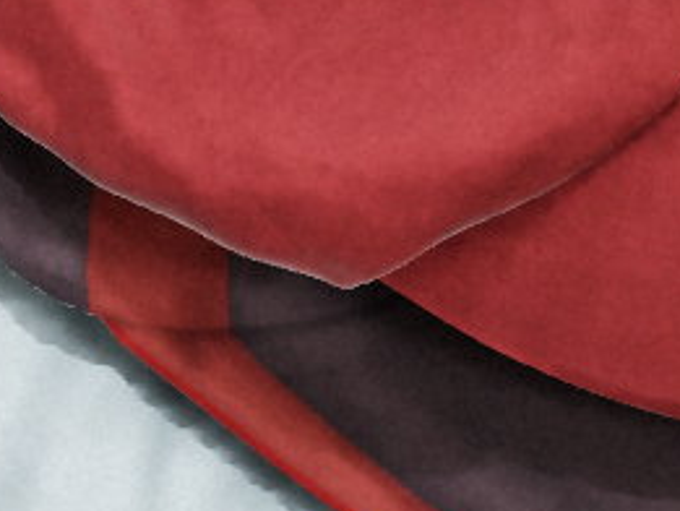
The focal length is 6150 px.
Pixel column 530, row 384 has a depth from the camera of 977 millimeters.
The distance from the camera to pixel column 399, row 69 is 930 millimeters.
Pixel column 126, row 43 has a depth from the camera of 955 millimeters.
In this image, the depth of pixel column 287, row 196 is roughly 932 millimeters.
